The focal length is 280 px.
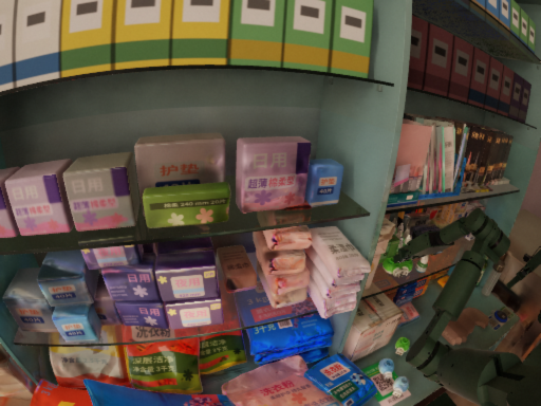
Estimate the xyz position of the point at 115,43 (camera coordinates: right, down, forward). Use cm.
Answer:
(-25.7, -26.4, 36.2)

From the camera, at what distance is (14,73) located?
30.6 cm

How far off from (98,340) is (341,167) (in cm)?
72.2

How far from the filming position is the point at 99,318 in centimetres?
56.9

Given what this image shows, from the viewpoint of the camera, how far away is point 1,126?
1.623 ft

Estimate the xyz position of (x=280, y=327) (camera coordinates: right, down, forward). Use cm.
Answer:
(3.0, 37.1, 77.9)

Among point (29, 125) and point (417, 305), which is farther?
point (417, 305)

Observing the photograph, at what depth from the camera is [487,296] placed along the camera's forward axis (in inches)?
42.71

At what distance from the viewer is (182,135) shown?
542 millimetres

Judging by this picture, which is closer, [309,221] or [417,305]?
[309,221]

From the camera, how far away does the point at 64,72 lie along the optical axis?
1.144ft

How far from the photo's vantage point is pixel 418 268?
2.842 ft

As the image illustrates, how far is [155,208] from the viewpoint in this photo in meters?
0.494

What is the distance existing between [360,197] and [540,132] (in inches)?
40.03

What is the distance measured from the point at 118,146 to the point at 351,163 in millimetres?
610

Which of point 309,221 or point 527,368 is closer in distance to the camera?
point 527,368

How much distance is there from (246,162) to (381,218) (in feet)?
1.089
